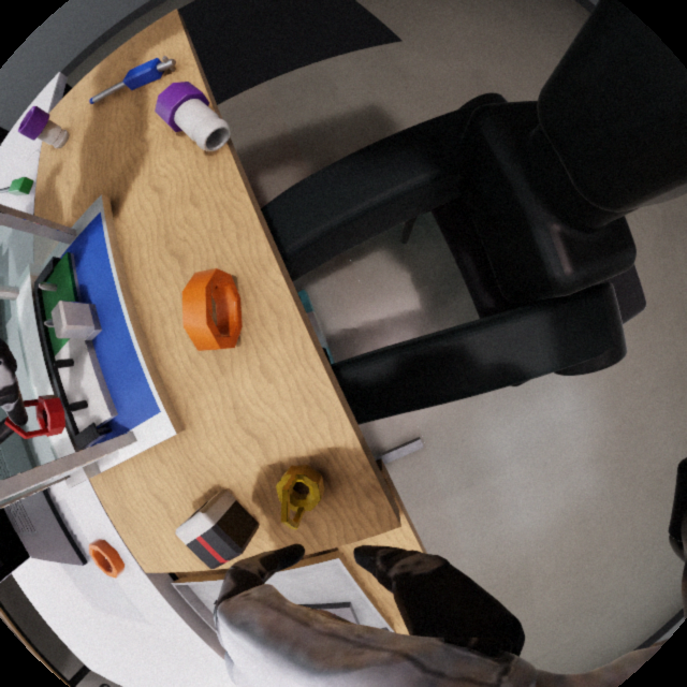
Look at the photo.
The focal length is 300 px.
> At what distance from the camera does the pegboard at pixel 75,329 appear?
14.3 cm
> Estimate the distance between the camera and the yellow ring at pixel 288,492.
13.6 cm
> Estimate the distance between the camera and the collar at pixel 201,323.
13.0 cm
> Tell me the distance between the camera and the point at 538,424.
85.1 cm
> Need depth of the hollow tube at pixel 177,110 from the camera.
14.5 cm
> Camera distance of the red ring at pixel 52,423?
12.2 cm
